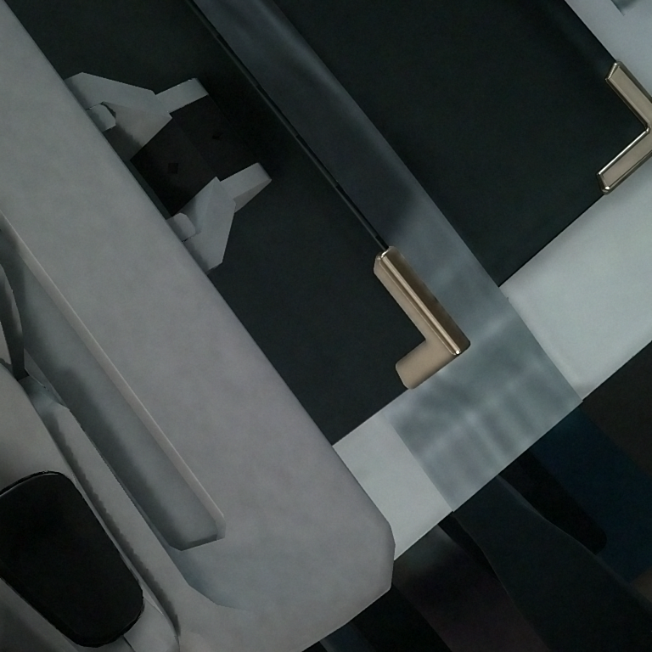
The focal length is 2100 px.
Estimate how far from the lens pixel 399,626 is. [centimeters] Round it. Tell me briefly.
It's roughly 108 centimetres from the lens.
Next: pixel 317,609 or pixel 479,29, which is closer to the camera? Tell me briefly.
Pixel 317,609.
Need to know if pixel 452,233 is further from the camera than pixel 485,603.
no
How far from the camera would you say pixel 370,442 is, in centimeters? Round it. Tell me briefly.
Maybe 61 centimetres.
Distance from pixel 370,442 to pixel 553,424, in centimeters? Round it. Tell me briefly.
5 centimetres or so.
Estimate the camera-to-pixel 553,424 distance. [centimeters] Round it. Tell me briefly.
It's 61 centimetres away.
